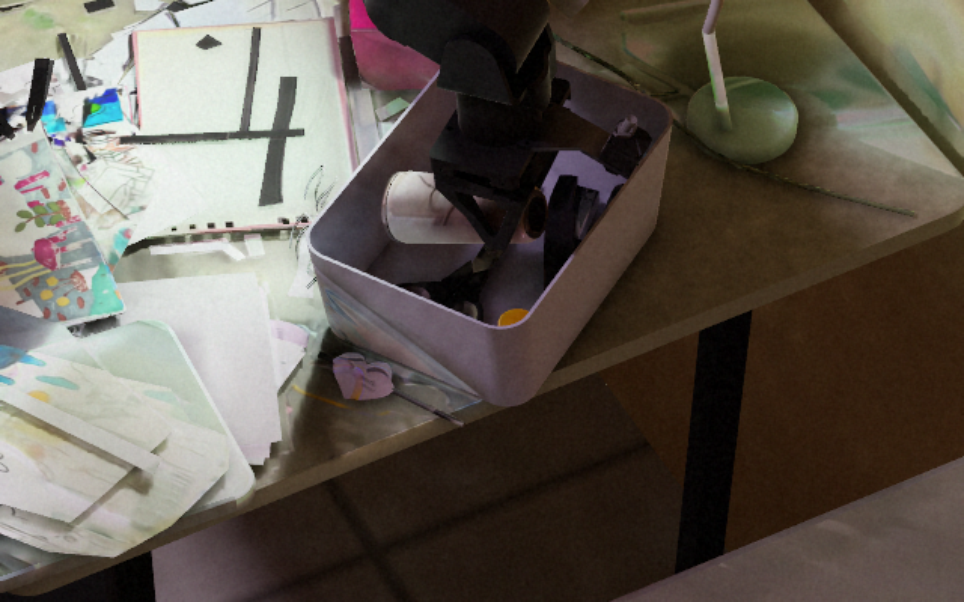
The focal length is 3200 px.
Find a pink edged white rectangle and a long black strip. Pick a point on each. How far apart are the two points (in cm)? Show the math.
Pink edged white rectangle: at (183, 83), depth ≈ 245.2 cm
Long black strip: at (302, 130), depth ≈ 241.7 cm
Difference across the image ≈ 10.0 cm
Depth difference = 245.2 − 241.7 = 3.5 cm
Straight-line distance = √(difference across the image² + depth difference²) = √(10.0² + 3.5²) = 10.6 cm
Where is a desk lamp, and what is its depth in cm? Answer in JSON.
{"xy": [726, 122], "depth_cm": 240.7}
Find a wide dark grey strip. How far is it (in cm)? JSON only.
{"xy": [273, 152], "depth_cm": 240.0}
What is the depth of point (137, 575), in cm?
239.3
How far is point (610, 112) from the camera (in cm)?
233.6
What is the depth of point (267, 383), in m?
2.248
